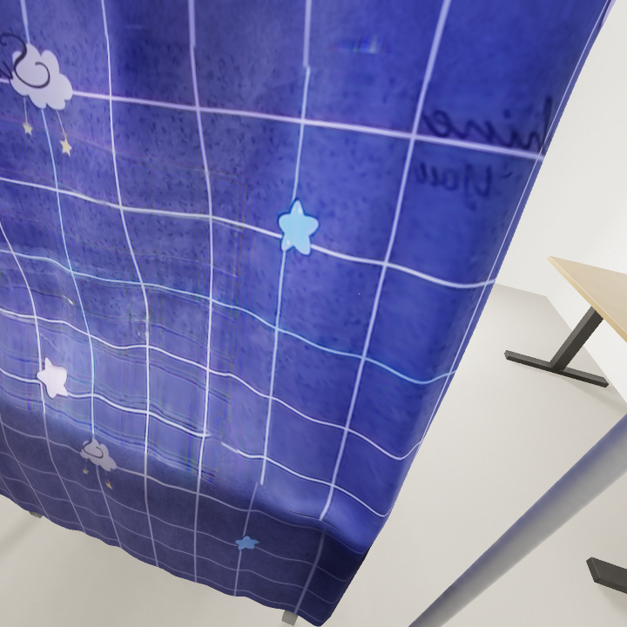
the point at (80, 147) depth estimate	370 mm
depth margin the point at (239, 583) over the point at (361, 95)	454 mm
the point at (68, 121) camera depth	365 mm
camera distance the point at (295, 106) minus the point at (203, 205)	-73 mm
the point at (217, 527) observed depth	606 mm
